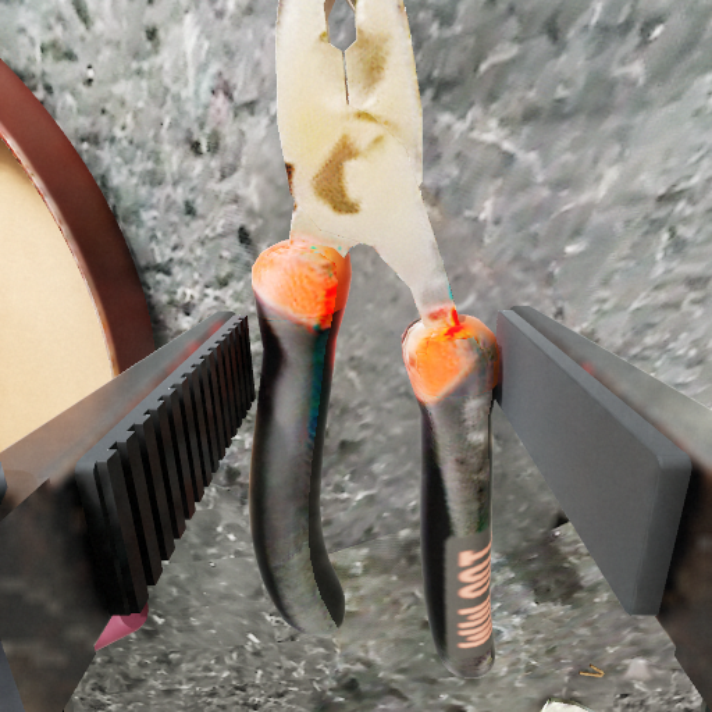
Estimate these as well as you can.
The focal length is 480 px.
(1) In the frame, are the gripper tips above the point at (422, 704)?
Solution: Yes.
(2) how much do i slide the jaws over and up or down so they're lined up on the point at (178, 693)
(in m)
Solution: 0.093 m to the left; 0.200 m down.
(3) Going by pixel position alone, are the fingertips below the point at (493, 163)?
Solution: Yes.
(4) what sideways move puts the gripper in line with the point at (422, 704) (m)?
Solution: 0.028 m to the right.
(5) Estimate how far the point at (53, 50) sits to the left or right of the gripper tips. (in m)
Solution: 0.092 m to the left.
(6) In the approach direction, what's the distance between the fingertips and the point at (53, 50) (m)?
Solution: 0.048 m.
